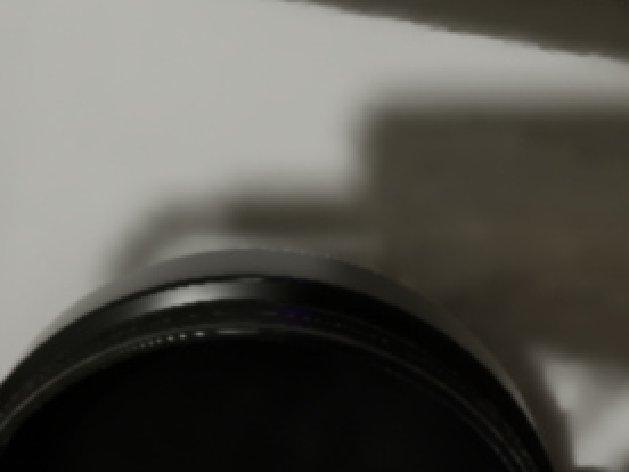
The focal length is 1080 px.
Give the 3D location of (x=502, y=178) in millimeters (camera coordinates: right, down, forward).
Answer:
(34, -10, 201)

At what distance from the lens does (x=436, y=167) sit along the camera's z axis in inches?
7.90

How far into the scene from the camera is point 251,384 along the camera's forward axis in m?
0.168

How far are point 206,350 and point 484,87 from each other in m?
0.071

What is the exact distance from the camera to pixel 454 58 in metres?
0.195

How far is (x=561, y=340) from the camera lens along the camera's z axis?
8.27 inches

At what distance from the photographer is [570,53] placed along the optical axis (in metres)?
0.194

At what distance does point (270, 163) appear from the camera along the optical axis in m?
0.201

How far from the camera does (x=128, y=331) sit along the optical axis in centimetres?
14.3

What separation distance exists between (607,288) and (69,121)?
106mm

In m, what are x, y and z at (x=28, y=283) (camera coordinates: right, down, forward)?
(-0.056, 0.009, 0.209)

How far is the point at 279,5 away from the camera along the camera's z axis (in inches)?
7.60

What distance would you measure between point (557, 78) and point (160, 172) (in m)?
0.074

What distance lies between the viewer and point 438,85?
196mm

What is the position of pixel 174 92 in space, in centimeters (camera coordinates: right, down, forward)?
(-2.6, -2.6, 19.8)
